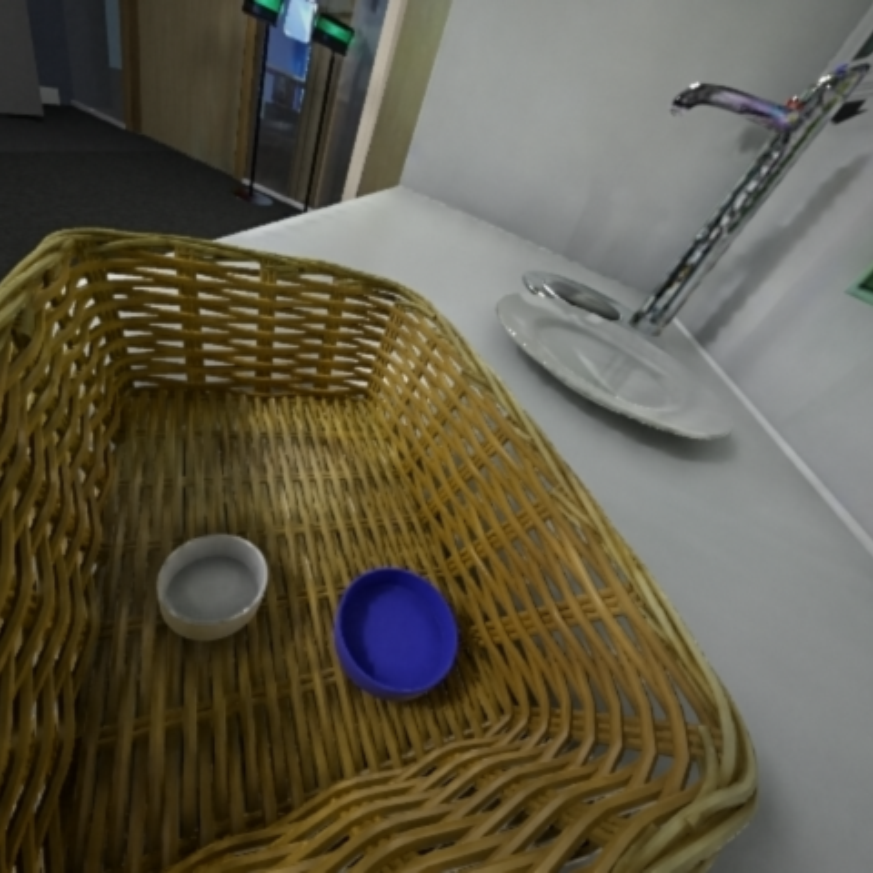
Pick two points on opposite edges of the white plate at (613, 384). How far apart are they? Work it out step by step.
Actual size ~ 22.5 cm
Edge pixels: (496, 308), (730, 425)
Apparent size = sqrt((730 - 496)**2 + (425 - 308)**2) = 262 px
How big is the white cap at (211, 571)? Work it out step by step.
Actual size ~ 3.1 cm
Edge pixels: (211, 534), (211, 639)
Apparent size = 639 - 534 = 105 px
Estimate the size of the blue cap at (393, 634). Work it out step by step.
Actual size ~ 4.0 cm
Edge pixels: (363, 573), (423, 692)
Apparent size = sqrt((423 - 363)**2 + (692 - 573)**2) = 133 px
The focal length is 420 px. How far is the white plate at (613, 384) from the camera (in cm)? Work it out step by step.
Depth = focal length * actual size / apparent size = 420 * 22.5 / 262 = 36.1 cm
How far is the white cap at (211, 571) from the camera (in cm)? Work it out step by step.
Depth = focal length * actual size / apparent size = 420 * 3.1 / 105 = 12.4 cm
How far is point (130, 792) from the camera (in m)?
0.096
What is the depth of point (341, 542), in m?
0.170
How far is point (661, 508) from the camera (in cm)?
26.9
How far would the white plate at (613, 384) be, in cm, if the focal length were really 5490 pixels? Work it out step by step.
Depth = focal length * actual size / apparent size = 5490 * 22.5 / 262 = 471.5 cm
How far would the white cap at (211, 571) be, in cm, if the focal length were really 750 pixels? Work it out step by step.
Depth = focal length * actual size / apparent size = 750 * 3.1 / 105 = 22.1 cm
